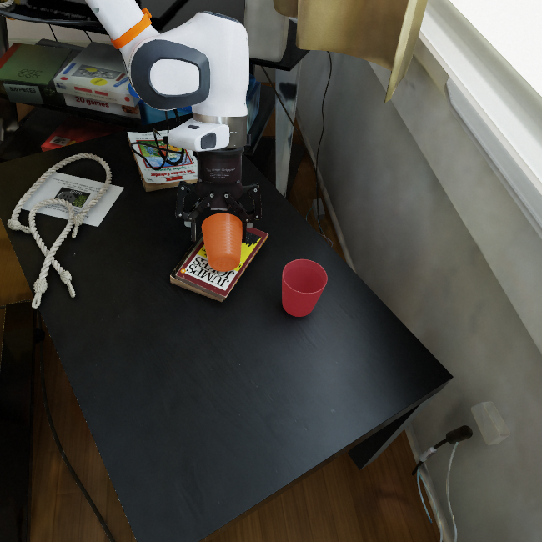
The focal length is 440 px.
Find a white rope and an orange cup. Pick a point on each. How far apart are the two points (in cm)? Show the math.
White rope: pixel (48, 260), depth ≈ 80.2 cm
Orange cup: pixel (217, 236), depth ≈ 77.1 cm
Difference in the image plane ≈ 31.1 cm
Depth difference = 80.2 - 77.1 = 3.1 cm
Distance = sqrt(difference in the image plane^2 + depth difference^2) = sqrt(31.1^2 + 3.1^2) = 31.3 cm
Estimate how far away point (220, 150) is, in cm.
70.5
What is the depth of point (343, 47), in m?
0.822
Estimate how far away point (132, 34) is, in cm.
68.1
